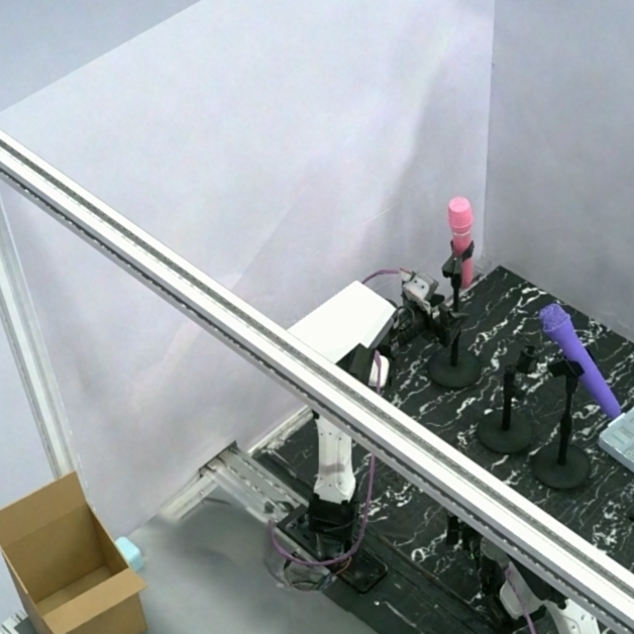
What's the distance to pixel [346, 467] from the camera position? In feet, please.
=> I'd estimate 7.5 feet.
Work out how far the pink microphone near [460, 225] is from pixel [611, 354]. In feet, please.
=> It comes to 1.7 feet.
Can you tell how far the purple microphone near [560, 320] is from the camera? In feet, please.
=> Approximately 7.4 feet.
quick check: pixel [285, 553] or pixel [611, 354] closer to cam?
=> Pixel [285, 553] is in front.
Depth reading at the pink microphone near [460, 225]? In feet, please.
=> Around 8.0 feet.
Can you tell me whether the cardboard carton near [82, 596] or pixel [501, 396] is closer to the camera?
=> That's the cardboard carton near [82, 596].
